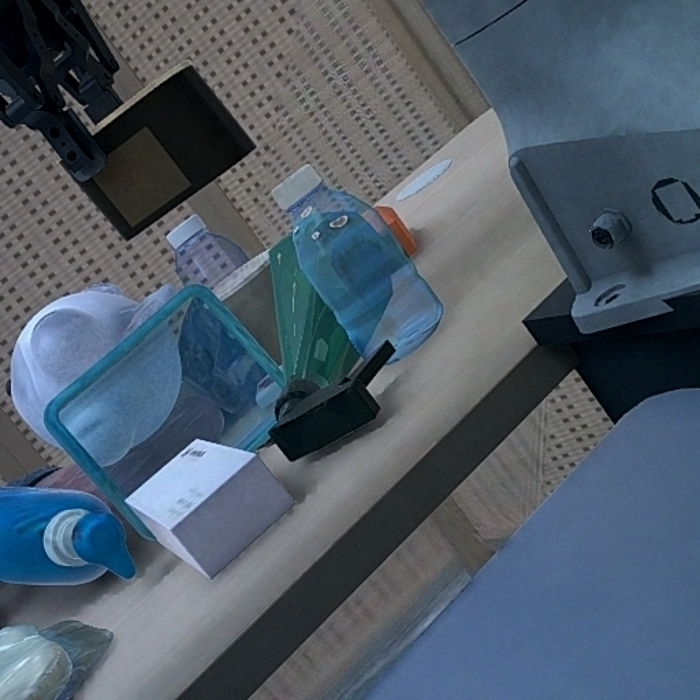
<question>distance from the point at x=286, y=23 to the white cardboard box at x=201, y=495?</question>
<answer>Around 115.5 centimeters</answer>
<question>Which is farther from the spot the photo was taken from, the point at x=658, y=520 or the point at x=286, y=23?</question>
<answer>The point at x=286, y=23</answer>
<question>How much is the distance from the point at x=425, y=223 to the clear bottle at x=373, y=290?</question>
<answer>Around 35.2 centimeters</answer>
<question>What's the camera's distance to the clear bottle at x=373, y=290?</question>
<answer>Around 73.7 centimeters</answer>
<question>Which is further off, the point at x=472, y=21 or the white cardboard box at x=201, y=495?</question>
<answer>The white cardboard box at x=201, y=495</answer>
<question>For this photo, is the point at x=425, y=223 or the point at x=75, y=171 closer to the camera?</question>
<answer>The point at x=75, y=171</answer>
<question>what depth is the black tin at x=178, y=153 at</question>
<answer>Around 69.1 centimeters</answer>
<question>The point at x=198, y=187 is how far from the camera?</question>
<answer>Around 69.8 centimeters</answer>
